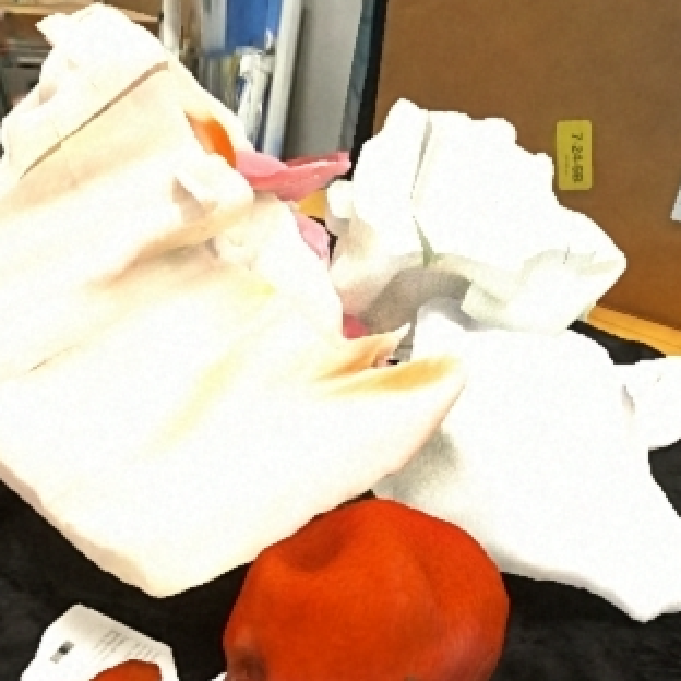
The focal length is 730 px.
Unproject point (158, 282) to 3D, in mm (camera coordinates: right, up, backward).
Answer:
(-72, 22, -303)

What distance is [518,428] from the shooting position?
275 mm

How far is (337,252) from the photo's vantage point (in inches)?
15.26

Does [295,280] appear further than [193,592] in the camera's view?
Yes

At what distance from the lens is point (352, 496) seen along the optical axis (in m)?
0.221

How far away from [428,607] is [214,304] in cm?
16.1

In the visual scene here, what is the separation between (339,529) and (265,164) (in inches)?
8.36

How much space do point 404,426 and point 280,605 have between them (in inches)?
2.64

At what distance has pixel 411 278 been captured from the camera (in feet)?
1.220

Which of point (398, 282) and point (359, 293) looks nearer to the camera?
point (359, 293)

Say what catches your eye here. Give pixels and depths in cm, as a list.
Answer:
- white cloth (531, 249): 35.8 cm
- pale cloth (36, 313): 29.1 cm
- cardboard box (636, 46): 49.2 cm

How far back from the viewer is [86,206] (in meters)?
0.305

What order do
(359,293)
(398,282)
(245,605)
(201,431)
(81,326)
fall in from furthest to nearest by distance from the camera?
1. (398,282)
2. (359,293)
3. (81,326)
4. (201,431)
5. (245,605)

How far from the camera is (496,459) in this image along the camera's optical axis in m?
0.251

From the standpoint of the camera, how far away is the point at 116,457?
0.829 ft

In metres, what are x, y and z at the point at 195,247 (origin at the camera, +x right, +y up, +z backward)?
(-0.058, 0.037, -0.311)

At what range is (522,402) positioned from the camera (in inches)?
11.57

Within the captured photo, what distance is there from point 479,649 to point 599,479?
0.367 ft
